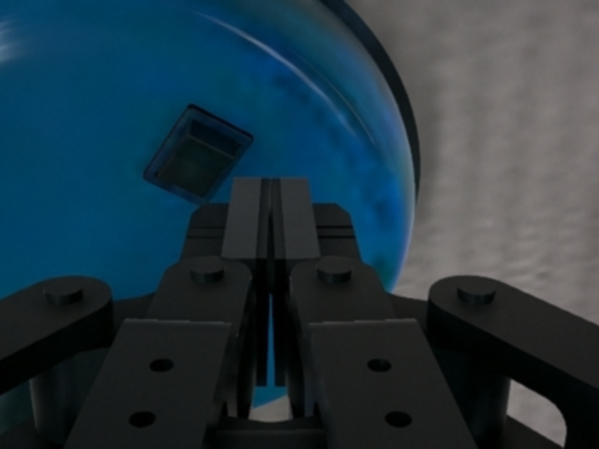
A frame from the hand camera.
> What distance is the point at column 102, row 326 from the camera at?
10.8 cm
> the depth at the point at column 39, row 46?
16.2 cm
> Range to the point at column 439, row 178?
21.8 cm
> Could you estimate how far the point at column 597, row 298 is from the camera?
24.7 cm
